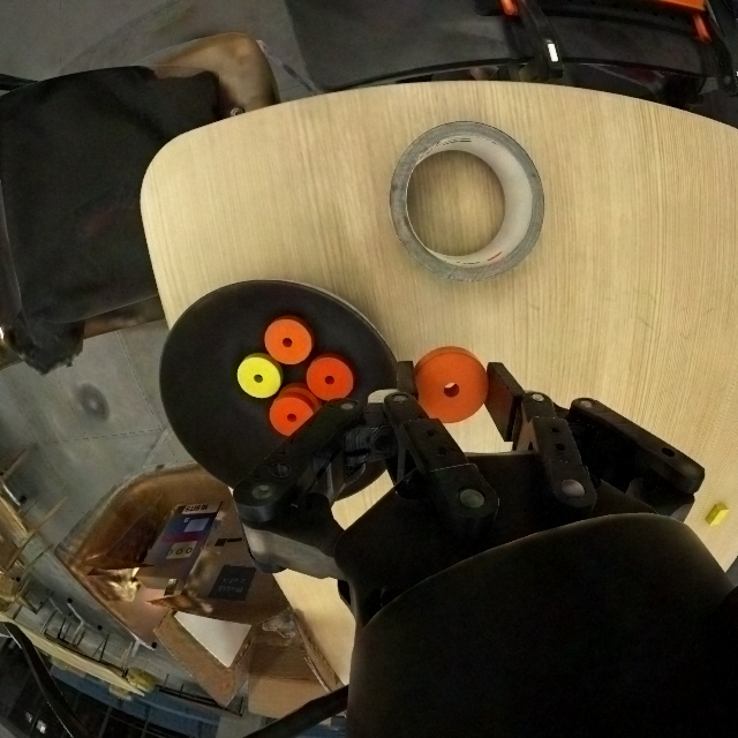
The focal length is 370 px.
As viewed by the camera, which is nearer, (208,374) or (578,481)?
(578,481)

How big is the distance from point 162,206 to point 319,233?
0.130m

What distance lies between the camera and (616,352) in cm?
27.4

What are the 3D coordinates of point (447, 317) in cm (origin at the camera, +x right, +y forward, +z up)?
(5.9, 26.9, 3.8)

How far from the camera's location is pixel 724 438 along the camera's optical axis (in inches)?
12.29

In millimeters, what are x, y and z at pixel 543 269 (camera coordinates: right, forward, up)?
(131, 250, 75)

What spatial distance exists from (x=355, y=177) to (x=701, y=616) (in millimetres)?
265

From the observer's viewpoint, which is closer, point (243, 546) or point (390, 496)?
point (390, 496)

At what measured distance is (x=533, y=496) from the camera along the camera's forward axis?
8.2 cm

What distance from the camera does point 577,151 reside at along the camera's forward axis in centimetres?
21.0

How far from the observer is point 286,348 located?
0.883 ft

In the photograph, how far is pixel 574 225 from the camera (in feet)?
0.767

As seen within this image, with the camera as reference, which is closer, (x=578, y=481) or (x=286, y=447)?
(x=578, y=481)

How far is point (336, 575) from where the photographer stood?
7.7cm

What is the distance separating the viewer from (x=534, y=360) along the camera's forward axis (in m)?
0.281

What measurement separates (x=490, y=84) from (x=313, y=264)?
18.6 cm

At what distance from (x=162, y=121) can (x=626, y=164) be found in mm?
521
